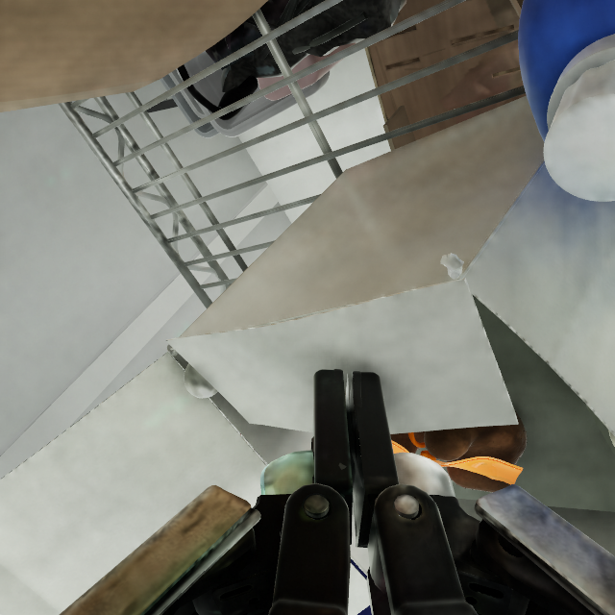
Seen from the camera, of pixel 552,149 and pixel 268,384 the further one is pixel 268,384.
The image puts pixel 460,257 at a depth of 4.9 inches.
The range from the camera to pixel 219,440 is 8.5 inches.
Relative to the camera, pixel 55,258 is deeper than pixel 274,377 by 29.7 inches.
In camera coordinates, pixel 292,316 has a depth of 6.0 inches.
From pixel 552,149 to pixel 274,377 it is 3.9 inches.
